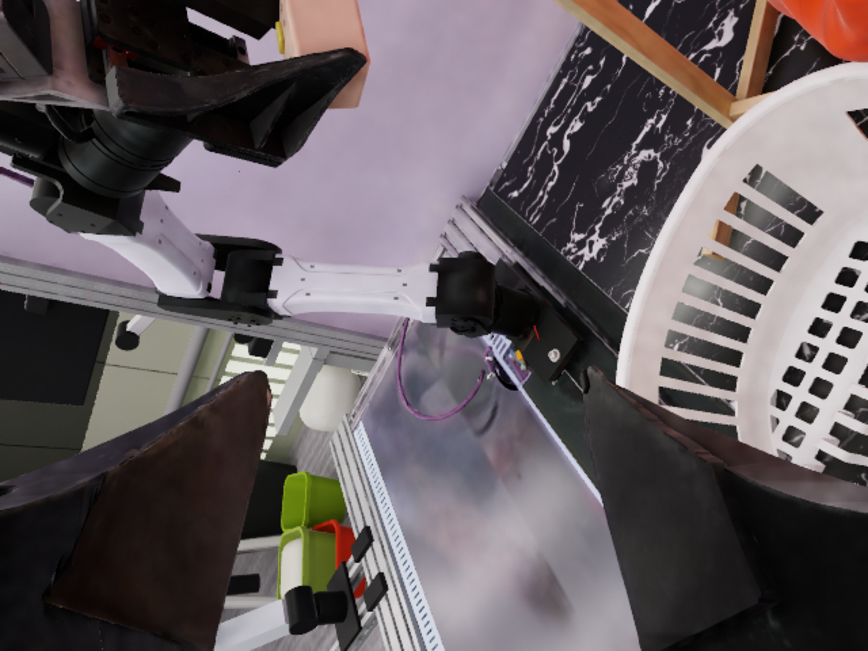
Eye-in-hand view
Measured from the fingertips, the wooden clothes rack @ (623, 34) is 397 mm away.
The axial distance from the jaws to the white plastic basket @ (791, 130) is 250 mm.
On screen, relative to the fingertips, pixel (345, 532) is lower.
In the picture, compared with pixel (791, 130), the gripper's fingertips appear lower.
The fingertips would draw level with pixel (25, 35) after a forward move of 170 mm.
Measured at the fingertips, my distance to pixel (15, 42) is 242 mm.
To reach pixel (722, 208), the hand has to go right.
